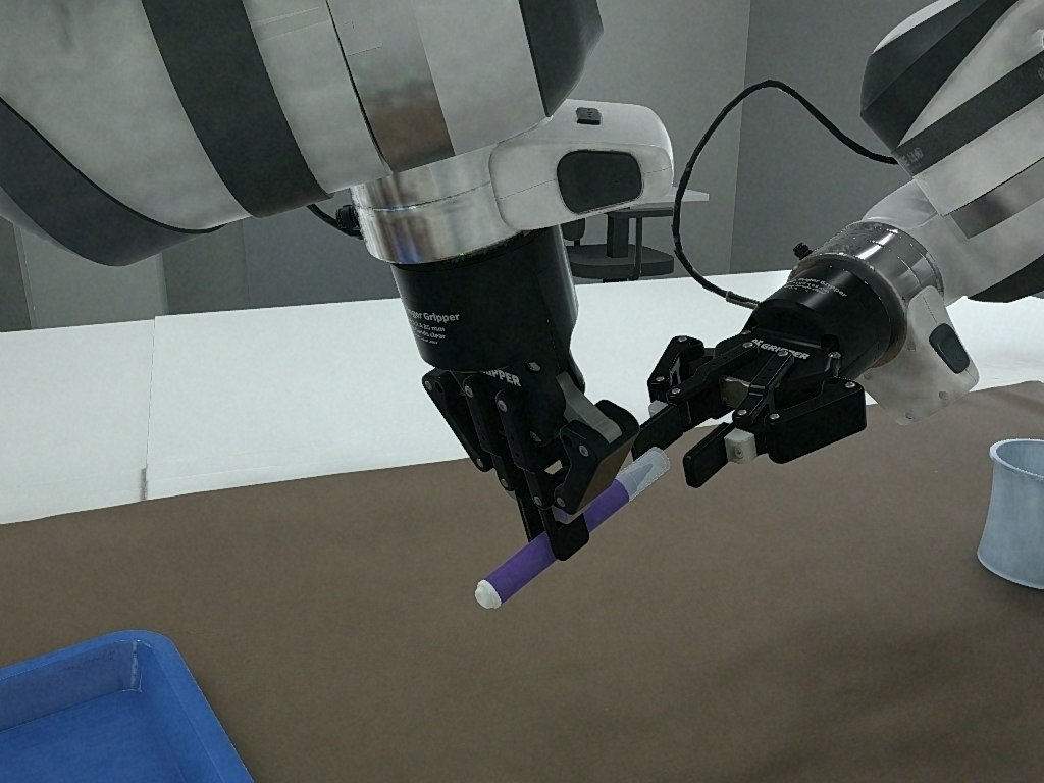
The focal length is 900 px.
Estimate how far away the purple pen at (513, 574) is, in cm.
45.5
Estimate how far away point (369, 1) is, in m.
0.21
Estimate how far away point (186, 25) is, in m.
0.21
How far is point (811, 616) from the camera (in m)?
0.68
